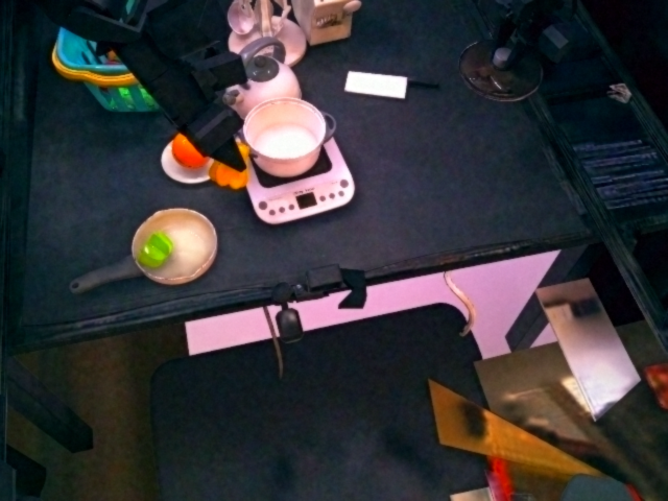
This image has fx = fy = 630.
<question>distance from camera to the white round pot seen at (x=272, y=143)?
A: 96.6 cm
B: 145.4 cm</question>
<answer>A</answer>
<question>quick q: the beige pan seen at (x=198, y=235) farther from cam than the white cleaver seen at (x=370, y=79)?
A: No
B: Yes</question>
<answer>A</answer>
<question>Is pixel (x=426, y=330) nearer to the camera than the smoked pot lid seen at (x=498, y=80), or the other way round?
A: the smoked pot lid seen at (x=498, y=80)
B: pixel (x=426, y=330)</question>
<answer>A</answer>
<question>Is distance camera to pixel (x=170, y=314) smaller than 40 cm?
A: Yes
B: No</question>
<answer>B</answer>
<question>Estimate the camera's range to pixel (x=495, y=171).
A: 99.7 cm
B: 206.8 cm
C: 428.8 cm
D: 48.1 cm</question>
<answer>A</answer>
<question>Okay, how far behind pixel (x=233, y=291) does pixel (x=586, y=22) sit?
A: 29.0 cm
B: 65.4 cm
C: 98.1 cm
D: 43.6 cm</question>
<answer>A</answer>
